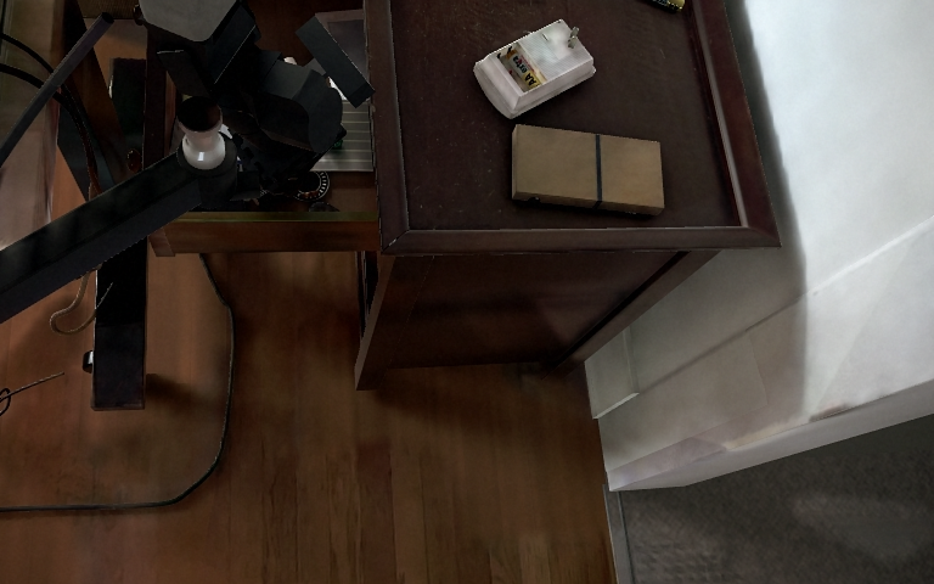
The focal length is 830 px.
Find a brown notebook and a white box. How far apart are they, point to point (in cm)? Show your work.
Brown notebook: pixel (607, 169), depth ≈ 87.9 cm
White box: pixel (558, 55), depth ≈ 89.5 cm
Gap in the image plane ≈ 13.5 cm
Depth gap = 89.5 - 87.9 = 1.6 cm
Straight-line distance = √(gap in the image plane² + depth gap²) = √(13.5² + 1.6²) = 13.6 cm
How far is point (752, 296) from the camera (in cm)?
100.2
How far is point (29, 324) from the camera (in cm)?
137.8
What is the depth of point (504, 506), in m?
1.427
